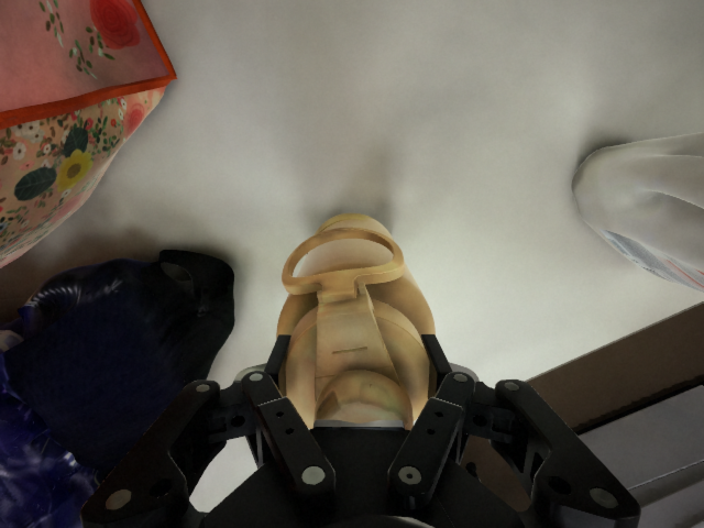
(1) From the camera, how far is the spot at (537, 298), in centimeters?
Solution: Approx. 44.4 cm
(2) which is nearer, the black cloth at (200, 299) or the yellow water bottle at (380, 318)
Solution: The yellow water bottle
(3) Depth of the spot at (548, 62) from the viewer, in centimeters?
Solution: Approx. 36.6 cm
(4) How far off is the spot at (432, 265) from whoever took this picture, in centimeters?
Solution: Approx. 42.9 cm
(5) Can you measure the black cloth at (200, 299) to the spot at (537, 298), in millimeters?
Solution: Approx. 390 mm
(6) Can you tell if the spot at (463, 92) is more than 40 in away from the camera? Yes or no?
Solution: No
